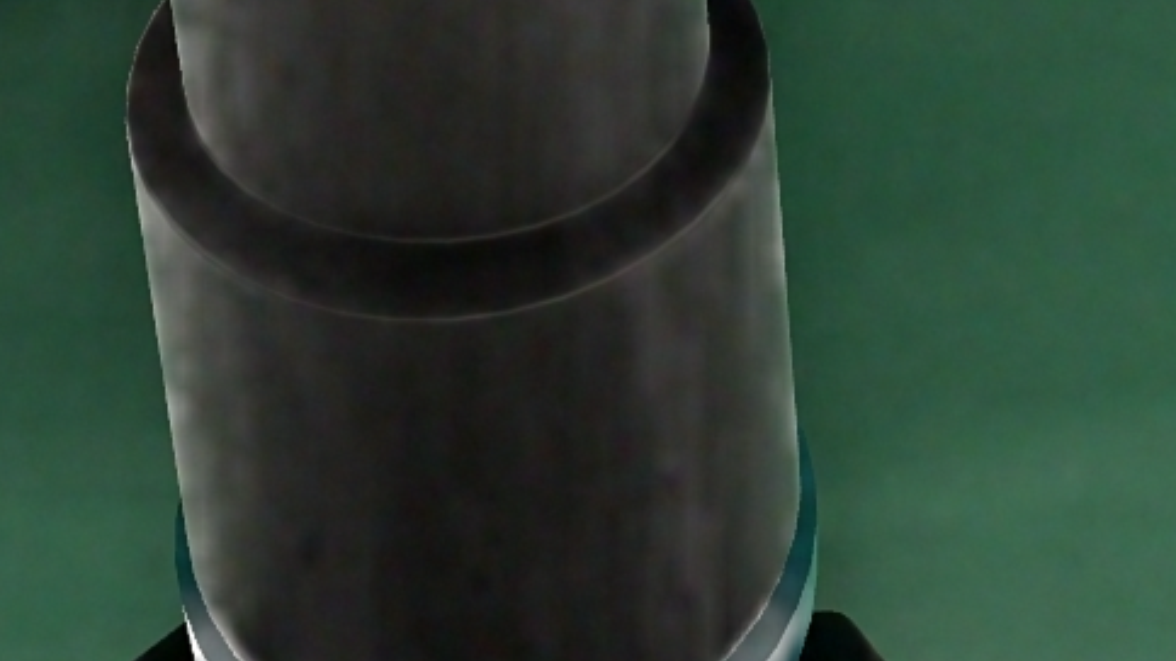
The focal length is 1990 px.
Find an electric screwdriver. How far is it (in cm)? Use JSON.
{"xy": [402, 535], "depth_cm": 8.8}
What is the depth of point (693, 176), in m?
0.083
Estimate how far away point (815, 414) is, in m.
0.141
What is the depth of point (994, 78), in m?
0.116
